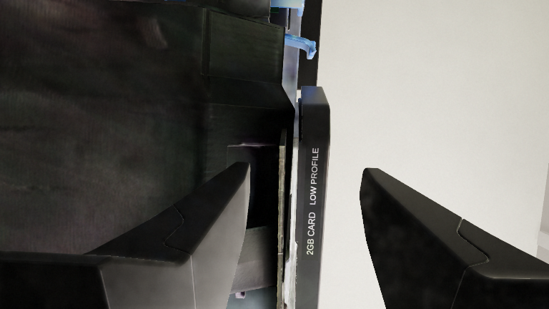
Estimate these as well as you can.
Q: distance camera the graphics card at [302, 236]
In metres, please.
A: 0.123 metres.
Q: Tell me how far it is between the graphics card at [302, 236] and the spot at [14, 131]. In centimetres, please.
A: 9.6 centimetres.
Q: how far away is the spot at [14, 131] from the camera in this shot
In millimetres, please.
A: 108 millimetres.
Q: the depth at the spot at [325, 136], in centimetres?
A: 11.0 centimetres.
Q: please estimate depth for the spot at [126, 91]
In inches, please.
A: 4.3 inches.
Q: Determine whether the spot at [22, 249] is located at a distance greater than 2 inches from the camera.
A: Yep.
